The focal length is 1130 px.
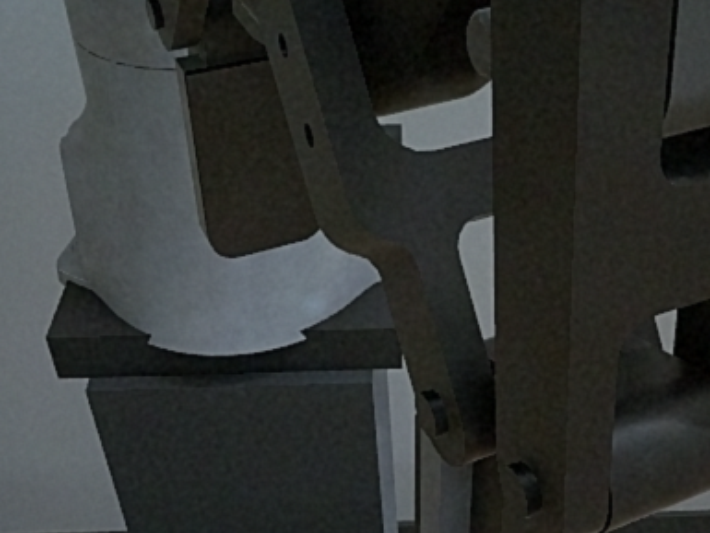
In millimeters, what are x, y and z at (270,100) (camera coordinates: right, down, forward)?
(-14, -28, 197)

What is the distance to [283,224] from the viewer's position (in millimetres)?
213

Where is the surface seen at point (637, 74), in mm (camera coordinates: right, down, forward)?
(19, -13, 75)

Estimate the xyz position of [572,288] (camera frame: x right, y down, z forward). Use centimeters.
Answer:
(1.6, 0.2, 8.1)

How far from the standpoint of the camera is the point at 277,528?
626mm

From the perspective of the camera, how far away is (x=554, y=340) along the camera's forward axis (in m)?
0.09

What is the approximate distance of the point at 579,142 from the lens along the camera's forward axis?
0.07m

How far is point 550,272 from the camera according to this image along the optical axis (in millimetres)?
84

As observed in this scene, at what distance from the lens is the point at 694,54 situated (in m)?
0.08

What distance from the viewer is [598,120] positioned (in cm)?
7.5

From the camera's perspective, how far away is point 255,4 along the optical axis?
0.12m

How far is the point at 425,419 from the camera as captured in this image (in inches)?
4.52
